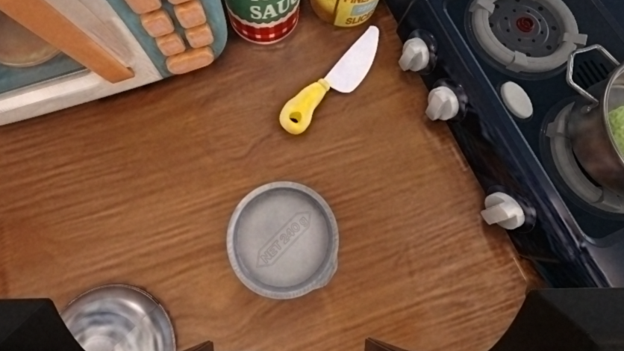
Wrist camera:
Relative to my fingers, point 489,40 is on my right.
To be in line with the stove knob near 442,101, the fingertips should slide 4.8 in right.
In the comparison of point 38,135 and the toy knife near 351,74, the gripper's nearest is the toy knife.
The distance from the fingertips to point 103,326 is 5.5 in.
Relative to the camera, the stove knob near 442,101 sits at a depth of 8.8 in.
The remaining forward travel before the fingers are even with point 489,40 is 4.8 in.
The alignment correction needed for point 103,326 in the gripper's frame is 4.9 in left and 1.5 in down.
